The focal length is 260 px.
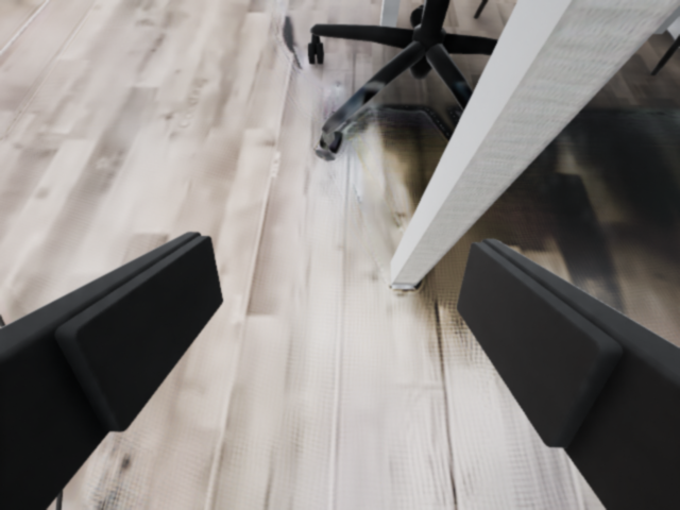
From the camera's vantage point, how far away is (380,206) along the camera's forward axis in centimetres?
64.1

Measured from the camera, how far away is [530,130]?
19.3cm

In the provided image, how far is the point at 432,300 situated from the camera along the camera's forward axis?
0.55 m

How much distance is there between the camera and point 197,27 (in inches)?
36.78

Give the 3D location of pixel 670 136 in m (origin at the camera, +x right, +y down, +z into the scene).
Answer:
(0.909, -0.325, 0.721)

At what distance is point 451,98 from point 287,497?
1025 mm

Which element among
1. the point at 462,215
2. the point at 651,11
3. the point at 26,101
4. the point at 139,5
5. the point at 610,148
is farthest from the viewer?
the point at 139,5

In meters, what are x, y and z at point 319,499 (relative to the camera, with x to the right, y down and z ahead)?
(-0.034, 0.399, 0.428)

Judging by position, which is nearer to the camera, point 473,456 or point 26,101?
point 473,456

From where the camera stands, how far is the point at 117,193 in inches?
26.04

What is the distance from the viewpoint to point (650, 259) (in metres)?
0.58

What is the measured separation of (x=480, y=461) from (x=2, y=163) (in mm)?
1313

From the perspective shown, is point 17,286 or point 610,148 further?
point 610,148

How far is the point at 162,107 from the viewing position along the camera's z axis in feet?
2.56

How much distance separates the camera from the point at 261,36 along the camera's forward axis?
0.91m

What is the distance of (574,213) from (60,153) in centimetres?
133.8

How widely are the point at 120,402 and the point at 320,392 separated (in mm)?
499

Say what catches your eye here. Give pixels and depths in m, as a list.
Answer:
- black office chair [430, 51]: 0.643 m
